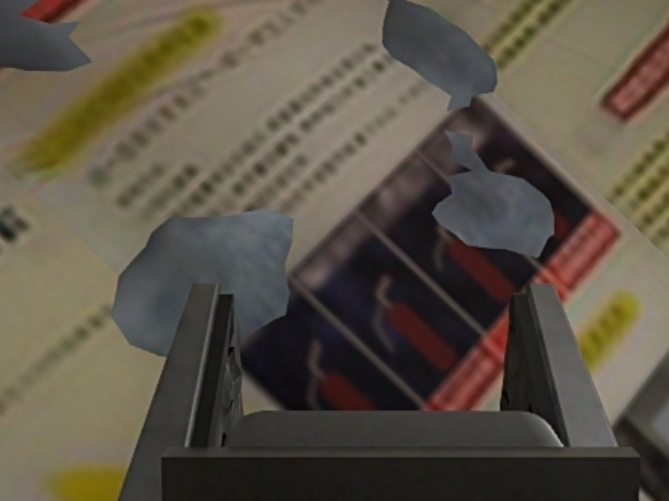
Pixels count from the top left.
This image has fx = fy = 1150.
**Question:** Depth reading at pixel column 446, row 30?
a. 489 millimetres
b. 262 millimetres
**Answer:** b. 262 millimetres

**Question:** Is pixel column 526, row 210 or pixel column 68, row 406 the nearer one?
a. pixel column 68, row 406
b. pixel column 526, row 210
**Answer:** a. pixel column 68, row 406

**Question:** Which of pixel column 659, row 9 and pixel column 150, row 172 is at the greater distance from the camera?
a. pixel column 150, row 172
b. pixel column 659, row 9
**Answer:** b. pixel column 659, row 9

**Question:** Distance, pixel column 150, row 172 to pixel column 443, row 248?
a. 30 millimetres
b. 14 millimetres
c. 133 millimetres
d. 63 millimetres
**Answer:** d. 63 millimetres

**Question:** Quick one: depth of pixel column 592, row 498?
a. 39 millimetres
b. 24 millimetres
c. 14 millimetres
d. 64 millimetres
**Answer:** d. 64 millimetres

**Question:** How far is it from pixel column 592, row 498 over to pixel column 659, row 9?
a. 111 millimetres
b. 222 millimetres
**Answer:** b. 222 millimetres

